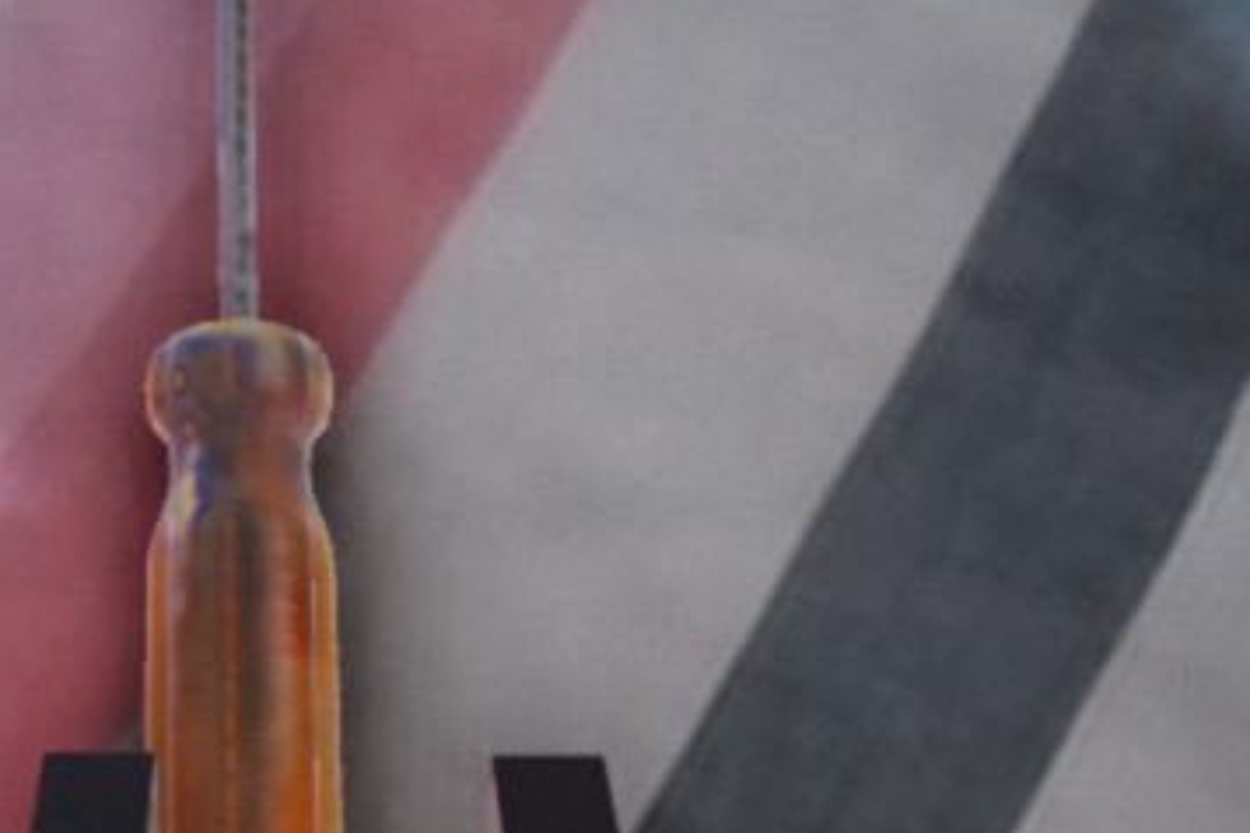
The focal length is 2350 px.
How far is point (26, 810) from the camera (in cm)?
19.0
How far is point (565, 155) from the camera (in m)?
0.207
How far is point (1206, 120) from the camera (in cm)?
20.9
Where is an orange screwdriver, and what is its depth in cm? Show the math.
Position in the image: (264, 663)
Edge pixels: (161, 514), (318, 511)
Apparent span = √((318 − 161)² + (514 − 511)²) = 157 px
Actual span ≈ 1.2 cm
Distance = focal length × actual span ÷ apparent span = 2350 × 1.2 ÷ 157 = 18.0 cm
